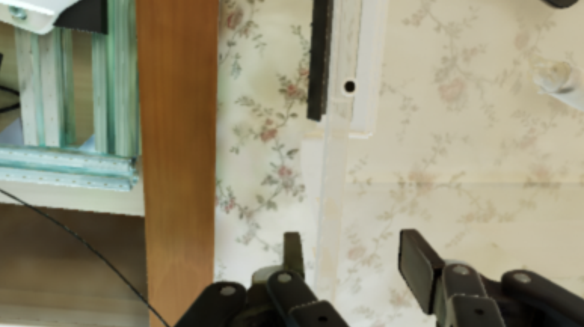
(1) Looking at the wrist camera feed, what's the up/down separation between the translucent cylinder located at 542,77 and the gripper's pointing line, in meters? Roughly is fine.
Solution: up: 0.07 m
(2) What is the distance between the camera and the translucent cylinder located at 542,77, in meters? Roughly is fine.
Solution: 0.43 m
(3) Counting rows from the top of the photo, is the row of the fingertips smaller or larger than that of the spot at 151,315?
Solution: smaller
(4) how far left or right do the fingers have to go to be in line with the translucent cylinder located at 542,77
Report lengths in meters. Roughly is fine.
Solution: right: 0.28 m
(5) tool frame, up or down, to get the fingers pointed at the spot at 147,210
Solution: down
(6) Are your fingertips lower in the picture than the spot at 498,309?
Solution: nope
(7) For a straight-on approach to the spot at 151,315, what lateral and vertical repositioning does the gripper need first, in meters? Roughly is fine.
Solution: left: 0.17 m / down: 0.17 m
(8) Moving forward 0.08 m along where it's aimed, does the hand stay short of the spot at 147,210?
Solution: yep
